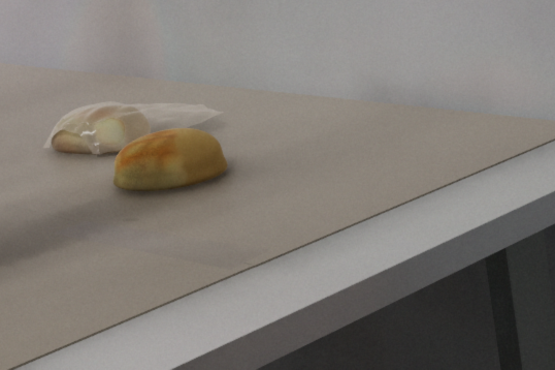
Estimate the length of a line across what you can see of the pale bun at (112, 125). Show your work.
Physical span ≈ 16.4 cm
Edges: (47, 138), (209, 108)
Span in the image = sqrt((209 - 47)^2 + (138 - 108)^2) = 165 px
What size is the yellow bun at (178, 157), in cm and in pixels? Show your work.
Physical span ≈ 9.3 cm
Edges: (114, 168), (221, 150)
Span in the image = sqrt((221 - 114)^2 + (168 - 150)^2) = 109 px
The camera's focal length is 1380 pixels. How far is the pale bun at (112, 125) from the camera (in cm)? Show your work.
Distance from the camera = focal length * physical span / span in the image = 1380 * 16.4 / 165 = 137.2 cm
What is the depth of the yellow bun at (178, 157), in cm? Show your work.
Distance from the camera = focal length * physical span / span in the image = 1380 * 9.3 / 109 = 117.7 cm
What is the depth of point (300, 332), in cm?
86.0
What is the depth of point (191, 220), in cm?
107.0
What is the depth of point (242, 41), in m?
1.538
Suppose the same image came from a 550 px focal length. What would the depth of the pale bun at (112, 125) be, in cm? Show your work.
Distance from the camera = focal length * physical span / span in the image = 550 * 16.4 / 165 = 54.7 cm
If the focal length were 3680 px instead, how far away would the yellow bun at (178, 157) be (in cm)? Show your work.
Distance from the camera = focal length * physical span / span in the image = 3680 * 9.3 / 109 = 314.0 cm
